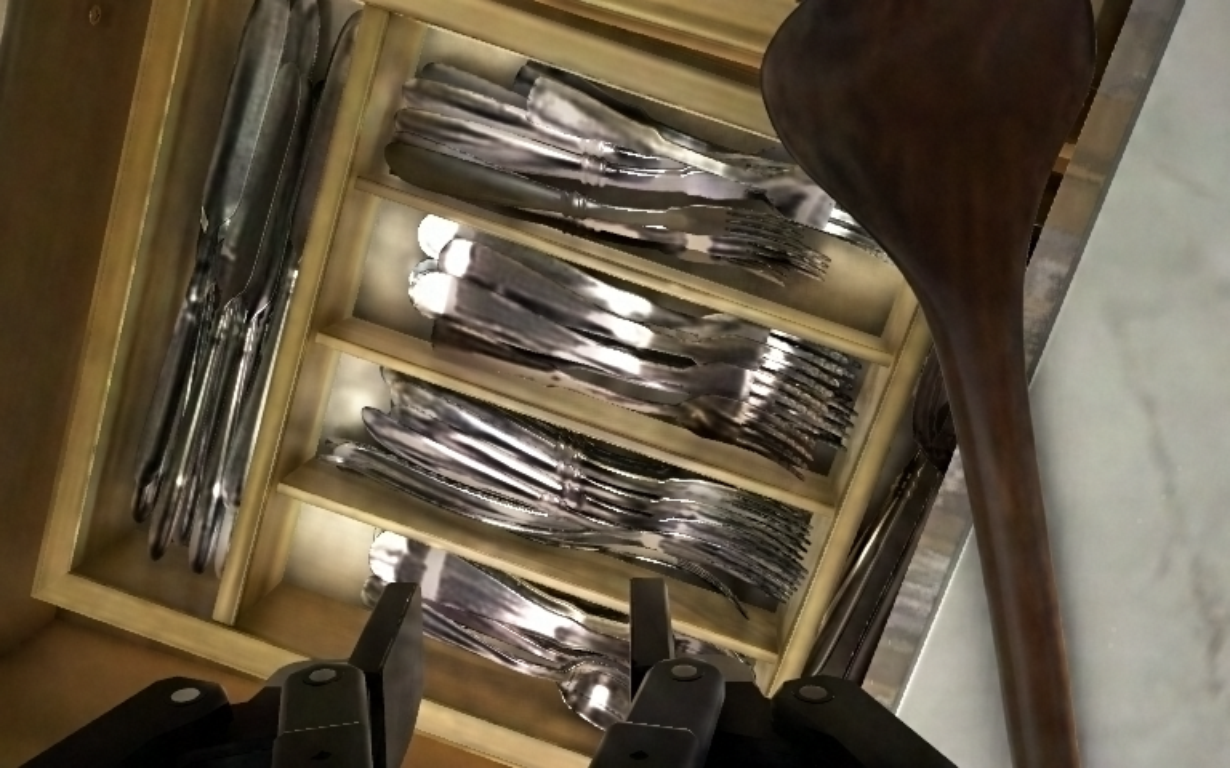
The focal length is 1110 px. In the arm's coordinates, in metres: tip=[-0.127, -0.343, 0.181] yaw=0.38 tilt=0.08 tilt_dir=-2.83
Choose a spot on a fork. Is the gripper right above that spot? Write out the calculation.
Fork: pixel (735, 383)
Spot straight below the gripper: (624, 370)
Offset right in the picture ≈ 0.046 m
Offset up in the picture ≈ -0.006 m
Picture right, in the arm's axes = (cos(yaw), sin(yaw)) = (cos(0.38), sin(0.38)) = (0.929, 0.371)
Picture up, in the arm's axes = (-sin(yaw), cos(yaw)) = (-0.371, 0.929)
Move = offset right * picture right + offset up * picture up = 0.046 * (0.929, 0.371) + (-0.006) * (-0.371, 0.929) = (0.045, 0.011) m
New position = tip + move = (-0.127, -0.343) + (0.045, 0.011) = (-0.082, -0.332) m
Distance to move = sqrt(0.045^2 + 0.011^2) = 0.046 m
Lined up (within 0.02 m)? 0.046 >= 0.02, so no
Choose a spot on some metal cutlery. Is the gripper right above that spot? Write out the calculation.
Metal cutlery: pixel (401, 154)
Spot straight below the gripper: (624, 370)
Offset right in the picture ≈ -0.092 m
Offset up in the picture ≈ 0.086 m
Picture right, in the arm's axes = (cos(yaw), sin(yaw)) = (cos(0.38), sin(0.38)) = (0.929, 0.371)
Picture up, in the arm's axes = (-sin(yaw), cos(yaw)) = (-0.371, 0.929)
Move = offset right * picture right + offset up * picture up = -0.092 * (0.929, 0.371) + 0.086 * (-0.371, 0.929) = (-0.117, 0.046) m
New position = tip + move = (-0.127, -0.343) + (-0.117, 0.046) = (-0.244, -0.297) m
Distance to move = sqrt((-0.117)^2 + 0.046^2) = 0.126 m
Lined up (within 0.02 m)? 0.126 >= 0.02, so no
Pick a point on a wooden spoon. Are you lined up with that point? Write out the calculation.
Wooden spoon: pixel (912, 103)
Spot straight below the gripper: (624, 370)
Offset right in the picture ≈ 0.081 m
Offset up in the picture ≈ 0.099 m
Picture right, in the arm's axes = (cos(yaw), sin(yaw)) = (cos(0.38), sin(0.38)) = (0.929, 0.371)
Picture up, in the arm's axes = (-sin(yaw), cos(yaw)) = (-0.371, 0.929)
Move = offset right * picture right + offset up * picture up = 0.081 * (0.929, 0.371) + 0.099 * (-0.371, 0.929) = (0.039, 0.122) m
New position = tip + move = (-0.127, -0.343) + (0.039, 0.122) = (-0.088, -0.221) m
Distance to move = sqrt(0.039^2 + 0.122^2) = 0.128 m
Lined up (within 0.02 m)? 0.128 >= 0.02, so no
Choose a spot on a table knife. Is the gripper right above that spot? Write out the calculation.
Table knife: pixel (159, 536)
Spot straight below the gripper: (624, 370)
Offset right in the picture ≈ -0.208 m
Offset up in the picture ≈ -0.081 m
Picture right, in the arm's axes = (cos(yaw), sin(yaw)) = (cos(0.38), sin(0.38)) = (0.929, 0.371)
Picture up, in the arm's axes = (-sin(yaw), cos(yaw)) = (-0.371, 0.929)
Move = offset right * picture right + offset up * picture up = -0.208 * (0.929, 0.371) + (-0.081) * (-0.371, 0.929) = (-0.163, -0.152) m
New position = tip + move = (-0.127, -0.343) + (-0.163, -0.152) = (-0.290, -0.495) m
Distance to move = sqrt((-0.163)^2 + (-0.152)^2) = 0.223 m
Lined up (within 0.02 m)? 0.223 >= 0.02, so no
